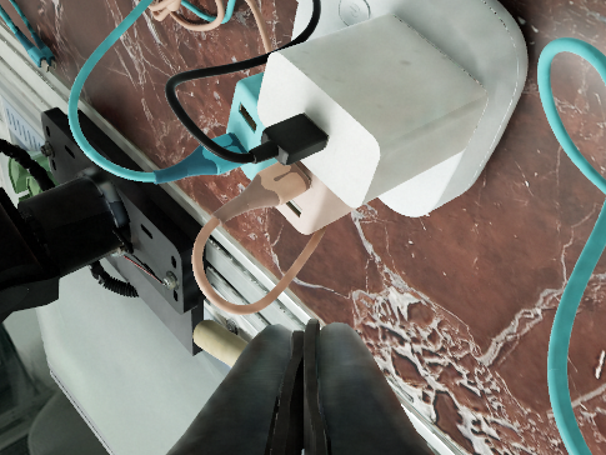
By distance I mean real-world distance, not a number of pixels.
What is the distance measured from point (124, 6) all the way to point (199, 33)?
8.8cm

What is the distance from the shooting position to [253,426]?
0.229 feet

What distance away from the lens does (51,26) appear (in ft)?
2.128

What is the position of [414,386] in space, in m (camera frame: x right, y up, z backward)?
(0.061, -0.087, -0.453)

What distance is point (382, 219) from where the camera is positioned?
1.349ft

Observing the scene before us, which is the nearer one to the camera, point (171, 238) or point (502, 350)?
point (502, 350)

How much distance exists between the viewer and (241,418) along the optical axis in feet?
0.235

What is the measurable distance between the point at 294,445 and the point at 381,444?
1.7 centimetres

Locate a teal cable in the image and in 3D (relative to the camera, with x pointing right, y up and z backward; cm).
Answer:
(580, 285), at (5.3, -1.1, -15.7)

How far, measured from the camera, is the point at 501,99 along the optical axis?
29.4 cm

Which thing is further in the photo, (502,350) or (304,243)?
(304,243)

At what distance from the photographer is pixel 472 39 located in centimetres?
28.0

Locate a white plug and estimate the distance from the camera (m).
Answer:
(360,130), 0.252 m

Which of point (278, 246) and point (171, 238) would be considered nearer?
point (278, 246)

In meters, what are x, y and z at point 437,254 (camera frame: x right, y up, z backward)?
(0.064, -0.013, -0.388)

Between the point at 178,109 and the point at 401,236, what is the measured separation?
0.184 metres

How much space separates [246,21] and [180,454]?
1.278ft

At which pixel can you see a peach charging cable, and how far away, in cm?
[198, 250], 27.8 cm

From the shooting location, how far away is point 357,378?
79 millimetres

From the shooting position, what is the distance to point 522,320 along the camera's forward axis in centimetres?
36.1
